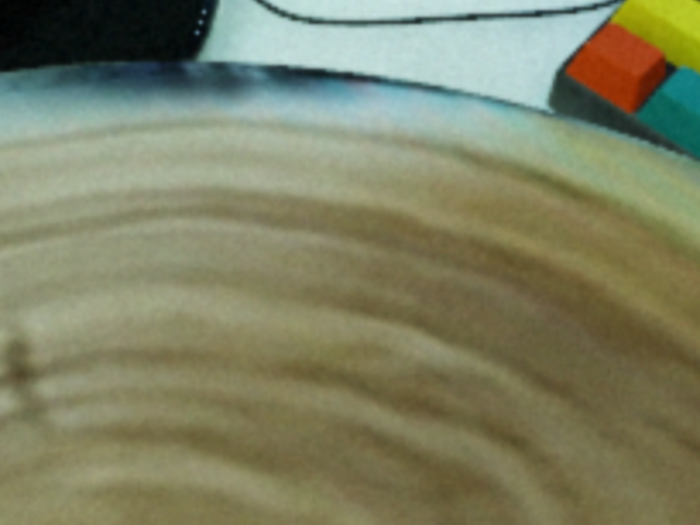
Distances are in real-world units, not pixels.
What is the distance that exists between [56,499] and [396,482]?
0.211 feet

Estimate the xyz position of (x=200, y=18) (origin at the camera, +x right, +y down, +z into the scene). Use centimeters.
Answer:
(-4.3, -7.0, 43.5)

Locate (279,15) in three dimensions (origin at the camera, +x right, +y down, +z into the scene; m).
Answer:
(-0.021, -0.074, 0.457)

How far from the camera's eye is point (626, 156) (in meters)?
0.363

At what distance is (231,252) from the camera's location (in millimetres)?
321

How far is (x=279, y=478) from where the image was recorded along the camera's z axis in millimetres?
288

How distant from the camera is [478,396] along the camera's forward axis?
307 mm

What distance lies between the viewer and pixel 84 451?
286mm

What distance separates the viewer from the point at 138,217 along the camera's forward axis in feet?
1.064

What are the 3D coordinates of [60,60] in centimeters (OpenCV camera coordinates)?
(-8.0, -5.6, 41.8)

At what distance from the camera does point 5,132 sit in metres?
0.338

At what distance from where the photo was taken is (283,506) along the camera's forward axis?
0.933 feet

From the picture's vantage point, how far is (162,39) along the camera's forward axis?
0.428 m
